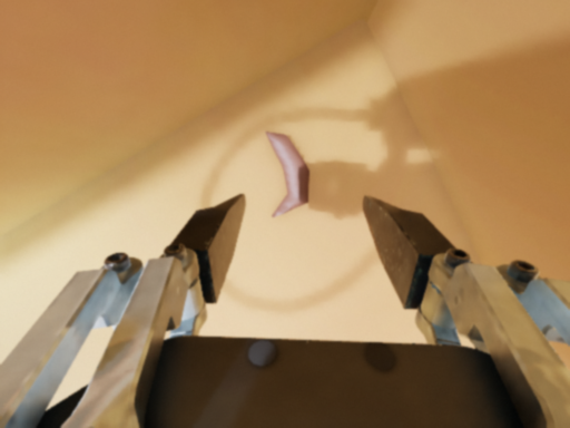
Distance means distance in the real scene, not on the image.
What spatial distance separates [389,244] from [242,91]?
168 mm

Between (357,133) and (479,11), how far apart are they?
100 mm

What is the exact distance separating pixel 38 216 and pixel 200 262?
23.8 cm

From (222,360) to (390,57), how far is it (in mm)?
219

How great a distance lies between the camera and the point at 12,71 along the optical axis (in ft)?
0.29

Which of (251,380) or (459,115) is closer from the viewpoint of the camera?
(251,380)

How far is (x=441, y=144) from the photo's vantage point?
0.18 meters

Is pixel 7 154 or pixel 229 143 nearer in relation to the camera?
pixel 7 154

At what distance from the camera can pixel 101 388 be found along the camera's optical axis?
3.3cm

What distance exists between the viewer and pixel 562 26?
0.09 m

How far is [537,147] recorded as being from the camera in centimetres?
11.8

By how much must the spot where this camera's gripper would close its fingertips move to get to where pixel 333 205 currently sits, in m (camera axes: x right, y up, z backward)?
(0.030, -0.001, -0.082)

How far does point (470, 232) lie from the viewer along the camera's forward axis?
0.21 m

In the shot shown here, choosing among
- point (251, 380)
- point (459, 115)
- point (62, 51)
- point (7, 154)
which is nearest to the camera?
point (251, 380)

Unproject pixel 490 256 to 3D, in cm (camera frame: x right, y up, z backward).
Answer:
(15.6, -3.3, -20.0)

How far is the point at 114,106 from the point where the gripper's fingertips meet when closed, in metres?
0.11

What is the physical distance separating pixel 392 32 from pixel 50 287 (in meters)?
0.34

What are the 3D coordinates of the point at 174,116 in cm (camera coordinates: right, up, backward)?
(-7.8, 6.9, -18.6)

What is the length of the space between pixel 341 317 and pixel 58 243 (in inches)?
9.94

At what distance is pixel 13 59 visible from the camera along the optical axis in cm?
8.5

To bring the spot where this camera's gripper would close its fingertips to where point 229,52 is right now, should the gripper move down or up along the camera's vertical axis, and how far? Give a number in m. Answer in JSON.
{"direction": "up", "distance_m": 0.083}

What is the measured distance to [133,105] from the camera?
0.15m

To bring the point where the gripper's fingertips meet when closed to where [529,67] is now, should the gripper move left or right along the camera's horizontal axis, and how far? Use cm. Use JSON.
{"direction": "right", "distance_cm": 8.7}

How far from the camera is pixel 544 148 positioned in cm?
11.5

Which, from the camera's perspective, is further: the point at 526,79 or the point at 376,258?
the point at 376,258

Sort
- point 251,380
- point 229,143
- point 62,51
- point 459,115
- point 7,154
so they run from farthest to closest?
point 229,143 → point 459,115 → point 7,154 → point 62,51 → point 251,380

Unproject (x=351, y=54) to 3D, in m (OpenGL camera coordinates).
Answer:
(0.050, 0.120, -0.198)
